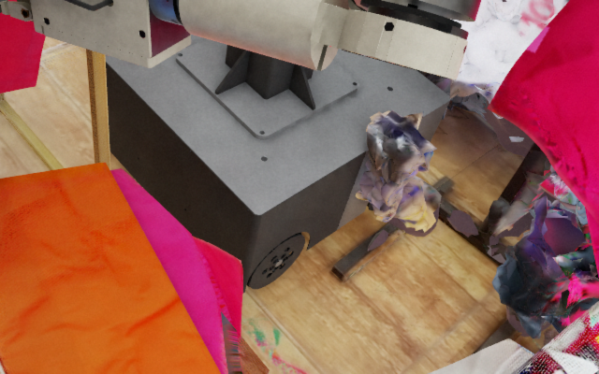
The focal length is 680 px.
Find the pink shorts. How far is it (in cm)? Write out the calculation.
Position in the image: (197, 296)
Opposite edges: (166, 273), (200, 255)
Size in pixels = √((200 − 166)² + (273 − 255)²) = 38 px
True size ≈ 4.1 cm
Depth = focal length × true size ÷ size in pixels = 680 × 4.1 ÷ 38 = 73.4 cm
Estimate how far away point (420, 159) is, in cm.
115.1
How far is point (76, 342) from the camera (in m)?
0.608
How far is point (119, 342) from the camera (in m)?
0.618
